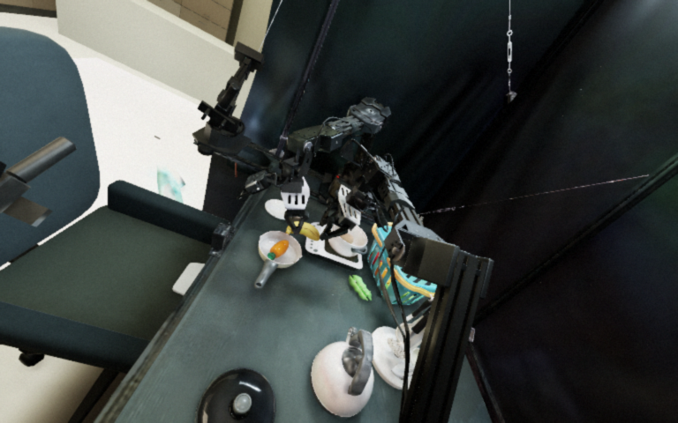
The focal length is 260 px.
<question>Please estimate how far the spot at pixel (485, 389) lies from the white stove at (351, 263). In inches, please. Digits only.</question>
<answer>17.9</answer>
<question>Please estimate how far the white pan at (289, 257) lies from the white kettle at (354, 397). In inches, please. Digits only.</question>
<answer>14.3</answer>
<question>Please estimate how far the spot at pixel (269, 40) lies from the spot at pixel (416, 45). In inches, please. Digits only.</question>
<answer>21.8</answer>
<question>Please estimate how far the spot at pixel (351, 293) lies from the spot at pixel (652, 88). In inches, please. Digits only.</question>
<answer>34.4</answer>
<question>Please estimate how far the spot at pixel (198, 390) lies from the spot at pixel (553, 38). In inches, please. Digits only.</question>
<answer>55.1</answer>
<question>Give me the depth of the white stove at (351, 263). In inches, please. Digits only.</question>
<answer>29.8</answer>
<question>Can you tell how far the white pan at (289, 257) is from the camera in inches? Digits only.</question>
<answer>27.7</answer>
